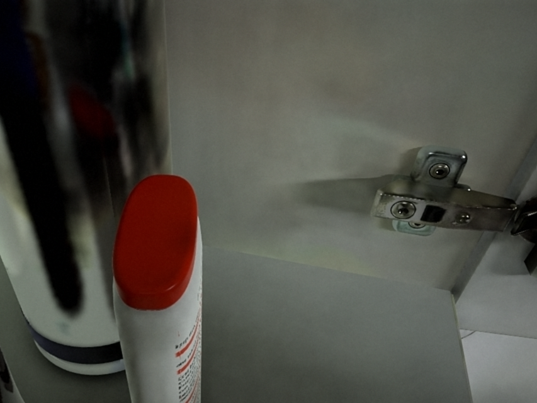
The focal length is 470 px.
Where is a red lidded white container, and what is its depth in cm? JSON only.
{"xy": [145, 292], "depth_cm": 11.1}
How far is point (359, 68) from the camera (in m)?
0.198
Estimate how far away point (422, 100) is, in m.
0.201
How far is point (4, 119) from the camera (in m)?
0.130
